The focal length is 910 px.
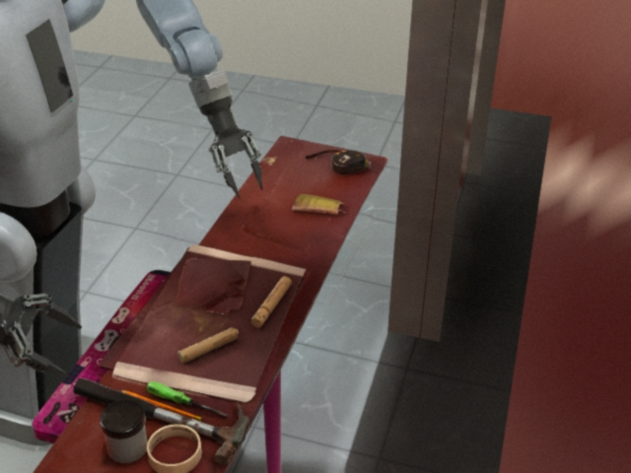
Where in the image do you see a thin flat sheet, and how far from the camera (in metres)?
(195,287), 1.859 metres

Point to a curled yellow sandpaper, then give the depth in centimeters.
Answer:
[329, 205], 208.3 centimeters

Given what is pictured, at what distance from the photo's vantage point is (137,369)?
5.496 feet

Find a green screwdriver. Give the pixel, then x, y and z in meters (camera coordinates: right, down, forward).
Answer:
(153,385), at (-0.288, 0.266, 1.622)

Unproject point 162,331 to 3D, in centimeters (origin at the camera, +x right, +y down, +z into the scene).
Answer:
(-29.5, 18.3, 175.6)

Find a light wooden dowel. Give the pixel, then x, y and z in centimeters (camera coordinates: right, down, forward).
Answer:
[277,297], at (-7.5, 12.0, 180.9)

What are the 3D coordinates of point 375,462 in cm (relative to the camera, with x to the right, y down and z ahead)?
(15.5, 59.0, 237.9)

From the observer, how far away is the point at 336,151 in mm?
2279

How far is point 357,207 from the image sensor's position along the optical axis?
2.108 metres

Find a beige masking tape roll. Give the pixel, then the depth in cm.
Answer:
[161,469], 148.6 cm

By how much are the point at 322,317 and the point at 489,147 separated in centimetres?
122.0

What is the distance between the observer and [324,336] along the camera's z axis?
2759mm

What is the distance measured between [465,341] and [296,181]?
34.24 inches

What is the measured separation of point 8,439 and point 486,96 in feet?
6.657

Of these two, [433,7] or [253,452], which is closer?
[433,7]

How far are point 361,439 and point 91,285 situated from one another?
105.6 centimetres

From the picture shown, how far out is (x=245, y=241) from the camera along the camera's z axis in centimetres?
199.8

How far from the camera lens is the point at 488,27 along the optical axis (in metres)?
3.129

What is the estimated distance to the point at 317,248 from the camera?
1.981m

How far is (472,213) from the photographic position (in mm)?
3279

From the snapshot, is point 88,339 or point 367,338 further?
point 367,338

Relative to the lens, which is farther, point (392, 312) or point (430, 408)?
point (392, 312)
